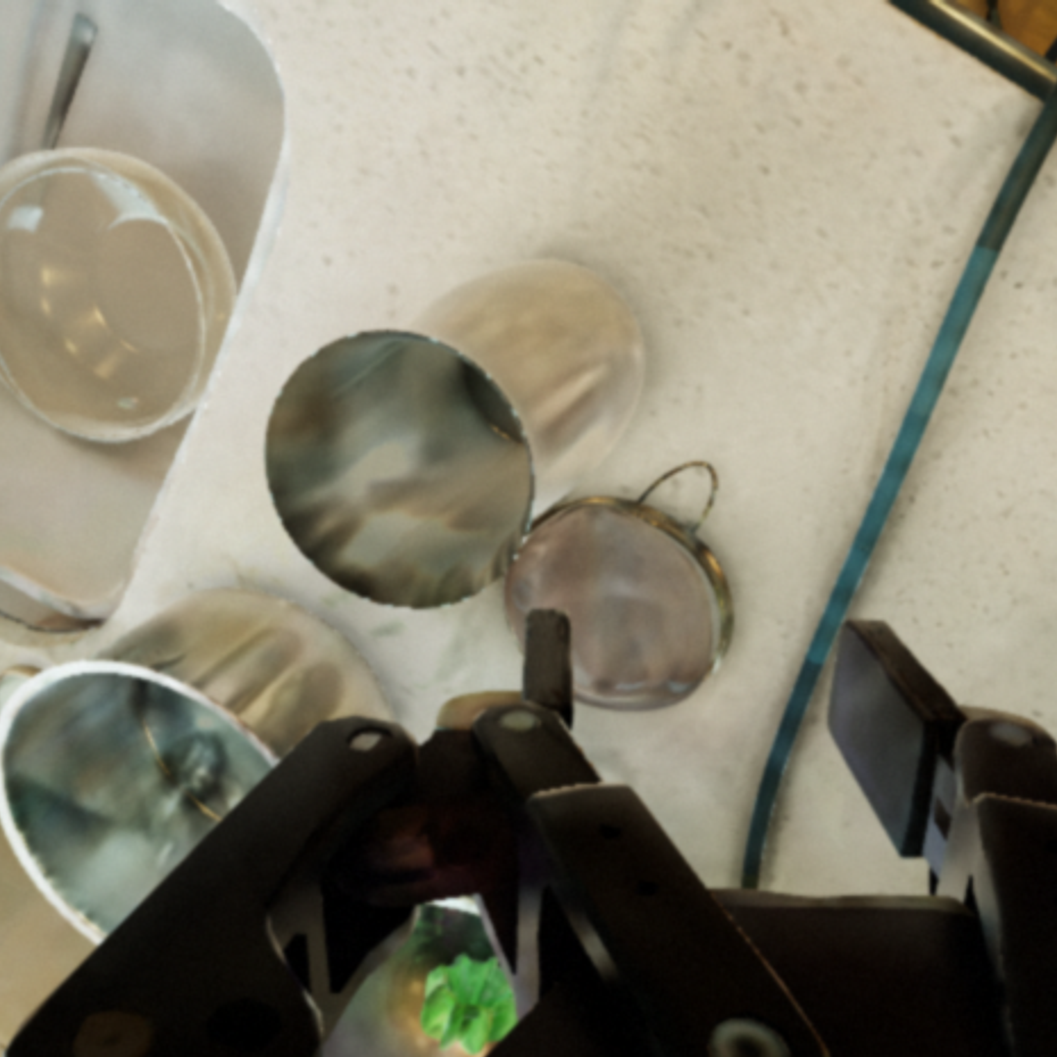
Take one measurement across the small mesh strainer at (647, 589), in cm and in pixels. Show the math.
True size ≈ 9.8 cm
Edges: (502, 608), (727, 579)
Apparent size = √((727 − 502)² + (608 − 579)²) = 227 px
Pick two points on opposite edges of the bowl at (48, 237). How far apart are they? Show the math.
True size ≈ 19.2 cm
Edges: (45, 419), (137, 159)
Apparent size = √((137 − 45)² + (419 − 159)²) = 276 px
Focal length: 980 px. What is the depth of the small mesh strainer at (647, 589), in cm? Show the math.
Distance from the camera = focal length × true size / apparent size = 980 × 9.8 / 227 = 42.3 cm
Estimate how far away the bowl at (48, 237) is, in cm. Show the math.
Distance from the camera = focal length × true size / apparent size = 980 × 19.2 / 276 = 68.2 cm
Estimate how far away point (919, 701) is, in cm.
13.6
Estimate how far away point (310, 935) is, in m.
0.101
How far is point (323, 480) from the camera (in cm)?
29.8
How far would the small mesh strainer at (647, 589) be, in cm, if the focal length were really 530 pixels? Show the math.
Distance from the camera = focal length × true size / apparent size = 530 × 9.8 / 227 = 22.9 cm
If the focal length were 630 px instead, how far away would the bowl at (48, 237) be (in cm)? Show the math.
Distance from the camera = focal length × true size / apparent size = 630 × 19.2 / 276 = 43.8 cm
